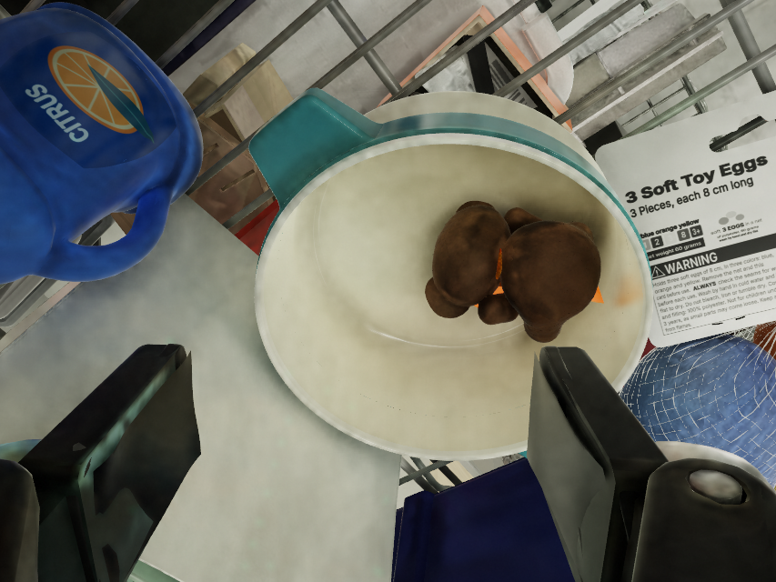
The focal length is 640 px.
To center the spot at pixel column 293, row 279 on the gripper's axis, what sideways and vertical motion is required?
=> left by 3.4 centimetres and down by 1.7 centimetres
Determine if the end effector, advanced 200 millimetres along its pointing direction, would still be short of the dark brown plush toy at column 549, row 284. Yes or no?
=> no
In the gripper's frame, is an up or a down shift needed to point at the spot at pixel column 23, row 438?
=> down
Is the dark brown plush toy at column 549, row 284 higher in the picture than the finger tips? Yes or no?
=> yes
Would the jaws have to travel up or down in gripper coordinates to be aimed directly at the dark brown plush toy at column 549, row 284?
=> down
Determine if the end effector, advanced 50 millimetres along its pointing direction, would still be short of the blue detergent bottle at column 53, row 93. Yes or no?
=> yes
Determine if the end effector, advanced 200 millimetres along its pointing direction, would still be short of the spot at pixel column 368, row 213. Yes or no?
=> no
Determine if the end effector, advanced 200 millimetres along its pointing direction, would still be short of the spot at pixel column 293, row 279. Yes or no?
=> no
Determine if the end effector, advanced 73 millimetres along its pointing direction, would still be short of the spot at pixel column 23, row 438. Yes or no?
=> no
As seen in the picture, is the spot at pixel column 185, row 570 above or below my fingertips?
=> below
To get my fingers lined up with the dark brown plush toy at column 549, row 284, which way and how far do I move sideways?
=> right by 5.7 centimetres
